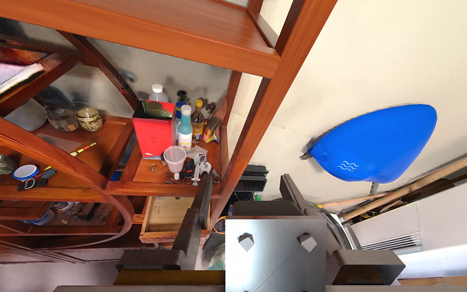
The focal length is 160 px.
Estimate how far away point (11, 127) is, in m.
0.270
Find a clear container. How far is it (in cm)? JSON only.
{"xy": [69, 124], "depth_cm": 54.5}
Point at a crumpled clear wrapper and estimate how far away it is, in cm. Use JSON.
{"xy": [190, 154], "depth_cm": 54.0}
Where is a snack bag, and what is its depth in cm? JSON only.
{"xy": [213, 121], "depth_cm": 54.3}
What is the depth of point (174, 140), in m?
0.530
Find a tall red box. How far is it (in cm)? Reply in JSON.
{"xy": [160, 134], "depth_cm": 43.2}
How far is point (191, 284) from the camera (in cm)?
6.1
